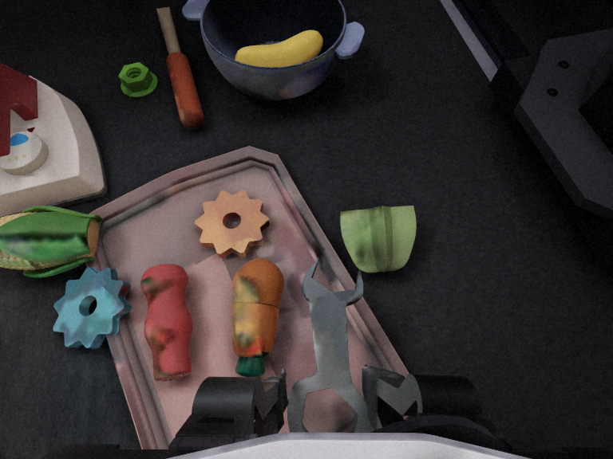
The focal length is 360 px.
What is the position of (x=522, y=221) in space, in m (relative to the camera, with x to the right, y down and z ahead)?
(0.168, -0.007, 0.280)

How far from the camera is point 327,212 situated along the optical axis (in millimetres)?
281

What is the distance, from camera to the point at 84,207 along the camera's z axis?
0.28 metres

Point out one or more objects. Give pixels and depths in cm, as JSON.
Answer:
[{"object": "orange toy carrot", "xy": [253, 332], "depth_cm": 21.1}, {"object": "toy screwdriver", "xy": [190, 121], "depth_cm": 29.8}, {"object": "red wavy toy", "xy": [165, 344], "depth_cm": 21.2}]

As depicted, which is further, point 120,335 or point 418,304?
point 418,304

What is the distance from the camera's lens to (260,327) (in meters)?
0.21

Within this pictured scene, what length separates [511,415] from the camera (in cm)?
22.3

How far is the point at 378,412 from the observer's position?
15.7cm

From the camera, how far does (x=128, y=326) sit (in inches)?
9.34

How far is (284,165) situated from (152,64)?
17.3 centimetres

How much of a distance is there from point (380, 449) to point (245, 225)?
0.669 ft

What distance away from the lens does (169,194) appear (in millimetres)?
278

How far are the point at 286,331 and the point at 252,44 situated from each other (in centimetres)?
27.7

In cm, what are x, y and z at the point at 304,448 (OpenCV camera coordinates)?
(0.0, 4.3, 7.1)

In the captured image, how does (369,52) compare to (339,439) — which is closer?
(339,439)

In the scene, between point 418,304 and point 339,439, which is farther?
point 418,304

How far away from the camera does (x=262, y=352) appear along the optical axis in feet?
0.70

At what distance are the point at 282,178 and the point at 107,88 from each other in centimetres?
19.5
